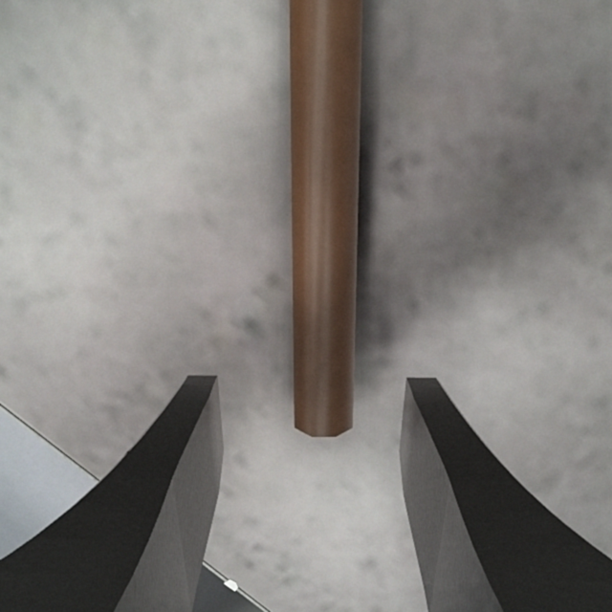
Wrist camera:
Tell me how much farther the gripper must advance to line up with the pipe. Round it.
I'd say 2 cm.
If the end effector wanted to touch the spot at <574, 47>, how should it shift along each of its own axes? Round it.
You'd move 6 cm right, 7 cm up and 4 cm forward.
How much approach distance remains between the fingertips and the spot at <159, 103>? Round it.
4 cm ahead.
